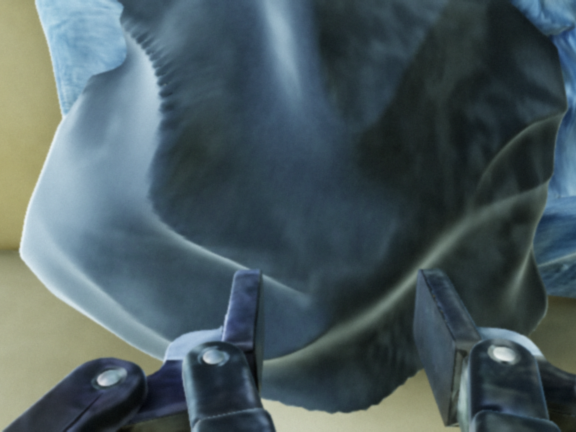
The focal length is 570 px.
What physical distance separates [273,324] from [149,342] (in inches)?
2.16

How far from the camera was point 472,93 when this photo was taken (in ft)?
0.657

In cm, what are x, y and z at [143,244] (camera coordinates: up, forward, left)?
(-1.0, 19.0, 4.8)

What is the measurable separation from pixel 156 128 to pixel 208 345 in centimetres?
9.2

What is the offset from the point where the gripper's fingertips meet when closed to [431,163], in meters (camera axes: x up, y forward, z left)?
(0.038, 0.022, -0.031)

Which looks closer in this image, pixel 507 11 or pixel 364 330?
pixel 364 330

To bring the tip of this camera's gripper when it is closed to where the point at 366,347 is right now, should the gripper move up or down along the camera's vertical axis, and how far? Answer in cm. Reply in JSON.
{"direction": "down", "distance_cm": 2.5}

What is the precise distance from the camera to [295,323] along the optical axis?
6.94 inches

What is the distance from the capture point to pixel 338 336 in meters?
0.183

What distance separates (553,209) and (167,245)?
0.590 ft

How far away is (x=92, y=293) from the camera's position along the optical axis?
21.3 cm

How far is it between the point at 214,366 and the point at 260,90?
0.105 m

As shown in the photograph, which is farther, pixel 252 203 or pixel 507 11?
pixel 507 11

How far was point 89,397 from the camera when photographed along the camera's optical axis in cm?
9.7

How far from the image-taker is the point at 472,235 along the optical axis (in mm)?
211

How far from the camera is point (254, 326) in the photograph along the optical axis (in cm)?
12.1

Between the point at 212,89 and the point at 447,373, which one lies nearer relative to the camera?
the point at 447,373

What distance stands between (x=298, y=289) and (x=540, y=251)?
0.553 feet

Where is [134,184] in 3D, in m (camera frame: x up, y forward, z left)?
(0.010, 0.184, 0.050)

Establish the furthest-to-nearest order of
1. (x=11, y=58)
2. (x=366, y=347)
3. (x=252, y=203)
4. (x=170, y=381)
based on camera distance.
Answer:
(x=11, y=58) → (x=366, y=347) → (x=252, y=203) → (x=170, y=381)

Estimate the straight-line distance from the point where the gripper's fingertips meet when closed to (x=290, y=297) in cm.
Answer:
2.5

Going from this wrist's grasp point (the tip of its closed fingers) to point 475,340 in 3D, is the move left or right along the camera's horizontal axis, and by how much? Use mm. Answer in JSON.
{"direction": "right", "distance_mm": 24}

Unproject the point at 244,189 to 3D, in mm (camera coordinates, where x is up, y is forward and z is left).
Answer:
(8, 178, 14)

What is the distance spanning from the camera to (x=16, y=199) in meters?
0.341

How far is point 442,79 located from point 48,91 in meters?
0.201

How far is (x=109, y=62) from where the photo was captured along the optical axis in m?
0.228

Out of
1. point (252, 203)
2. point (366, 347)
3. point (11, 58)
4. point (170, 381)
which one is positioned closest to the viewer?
point (170, 381)
